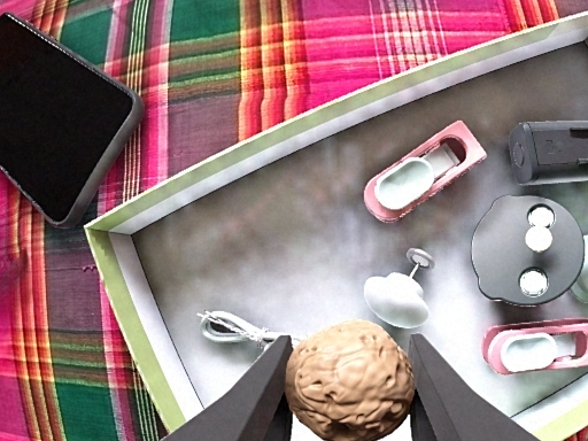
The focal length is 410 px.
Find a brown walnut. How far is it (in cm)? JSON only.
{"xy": [341, 373], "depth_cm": 8.7}
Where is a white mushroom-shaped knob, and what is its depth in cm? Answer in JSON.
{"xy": [410, 309], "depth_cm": 14.2}
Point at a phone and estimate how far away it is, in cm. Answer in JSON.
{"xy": [64, 137], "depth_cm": 17.2}
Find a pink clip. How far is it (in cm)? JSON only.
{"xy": [530, 351], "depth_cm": 14.6}
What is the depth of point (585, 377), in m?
0.159
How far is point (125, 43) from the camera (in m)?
0.183
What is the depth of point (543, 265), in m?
0.143
